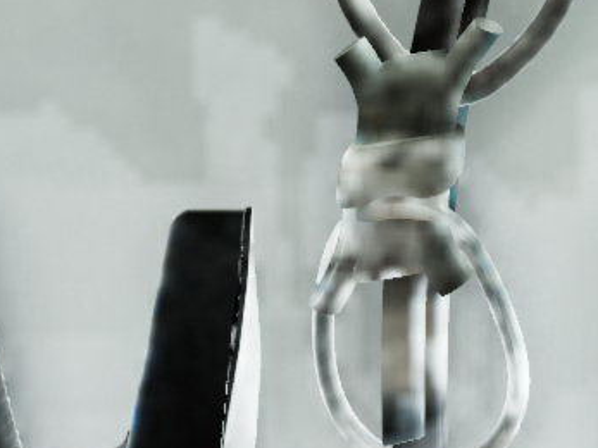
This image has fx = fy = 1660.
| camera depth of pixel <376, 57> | 15.4 cm. |
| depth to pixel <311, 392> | 18.2 cm. |
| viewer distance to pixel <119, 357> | 18.2 cm. |
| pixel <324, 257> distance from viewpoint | 16.1 cm. |
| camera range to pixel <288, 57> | 16.9 cm. |
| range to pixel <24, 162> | 17.5 cm. |
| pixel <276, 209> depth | 17.5 cm. |
